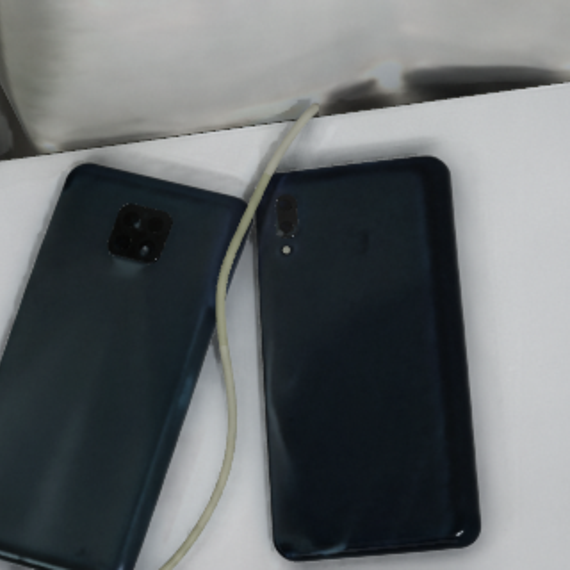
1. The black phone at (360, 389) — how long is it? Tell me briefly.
Around 15.9 cm, longest side.
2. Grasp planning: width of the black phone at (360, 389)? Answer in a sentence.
I'd say 8.0 cm.
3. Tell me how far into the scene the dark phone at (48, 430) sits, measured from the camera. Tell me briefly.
116.4 cm.
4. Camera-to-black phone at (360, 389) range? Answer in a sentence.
Its depth is about 115.8 cm.
